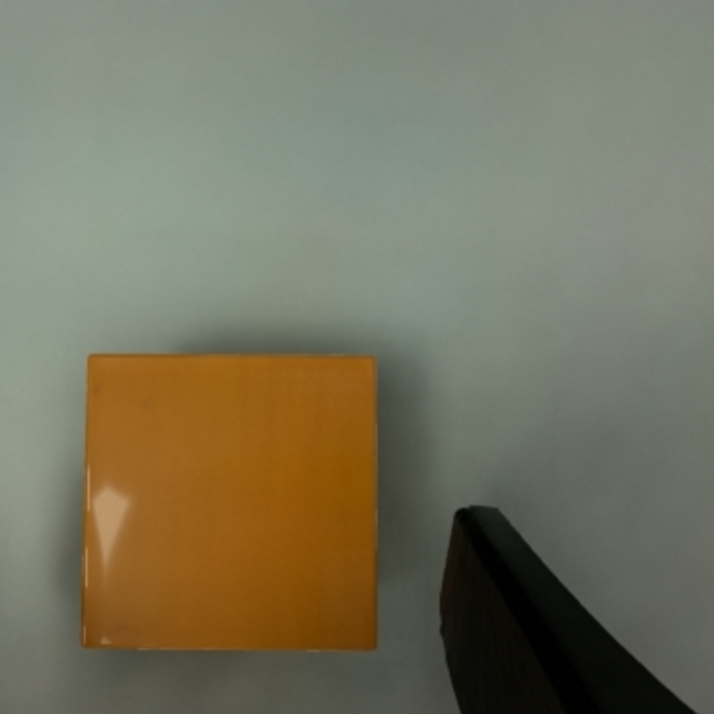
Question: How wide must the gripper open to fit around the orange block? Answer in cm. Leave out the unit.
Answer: 3.9

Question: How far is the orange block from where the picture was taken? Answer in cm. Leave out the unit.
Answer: 10.8

